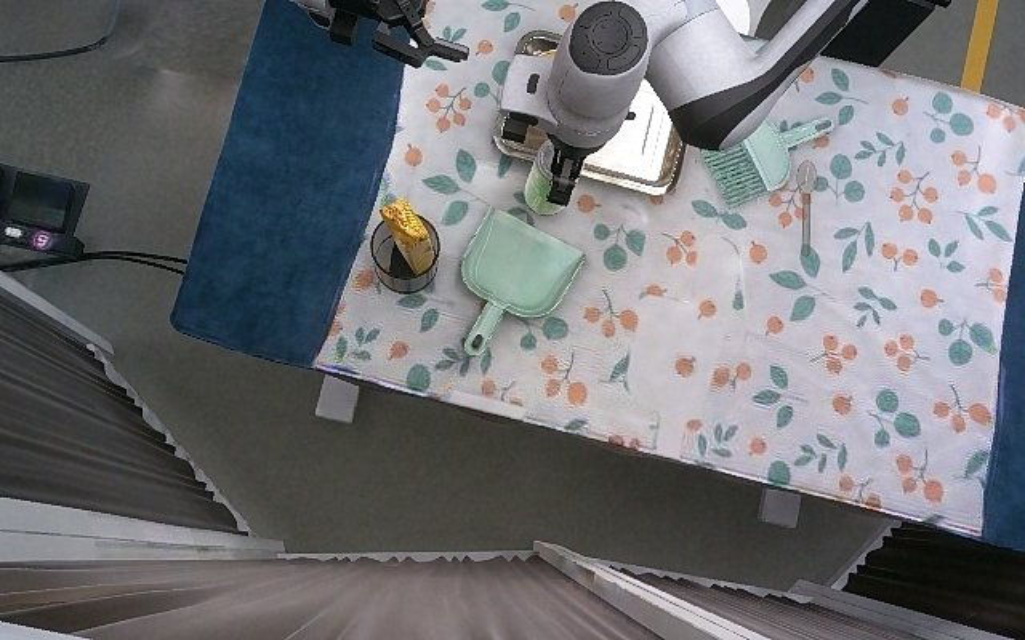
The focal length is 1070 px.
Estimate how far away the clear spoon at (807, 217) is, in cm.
148.7
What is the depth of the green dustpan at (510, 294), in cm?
135.7
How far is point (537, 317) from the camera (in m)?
1.384
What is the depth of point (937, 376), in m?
1.414
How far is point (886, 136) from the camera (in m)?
1.474
